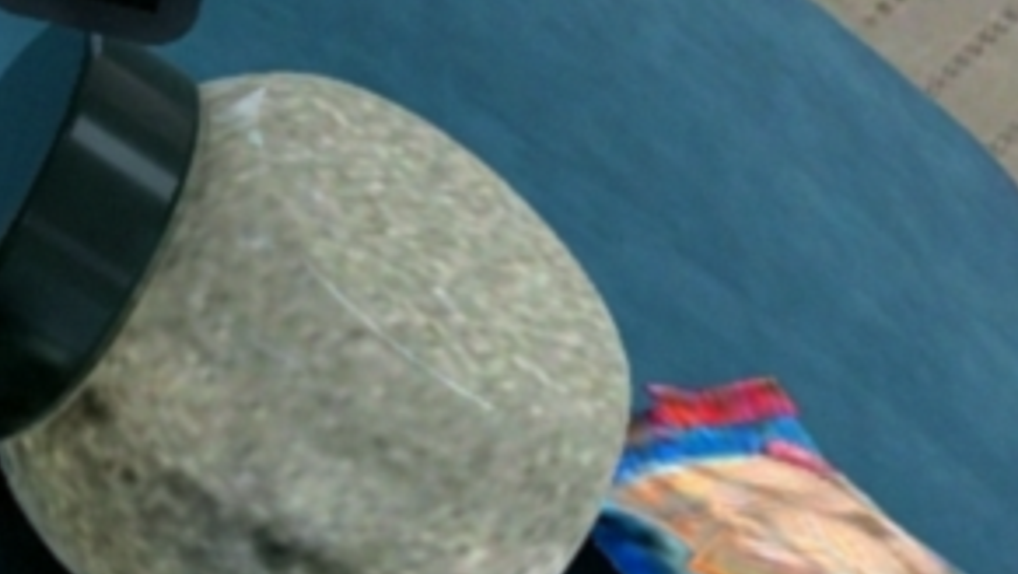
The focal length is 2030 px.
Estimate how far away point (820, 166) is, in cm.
70.2
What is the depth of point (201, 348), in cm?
26.3
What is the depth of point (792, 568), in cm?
39.1
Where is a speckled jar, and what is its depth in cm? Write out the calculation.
Position in the image: (253, 411)
Edge pixels: (133, 290), (580, 542)
Size in the image = sqrt((580 - 133)^2 + (542 - 290)^2) = 513 px
Actual size ≈ 7.2 cm
Distance from the camera = focal length * actual size / size in the image = 2030 * 7.2 / 513 = 28.5 cm
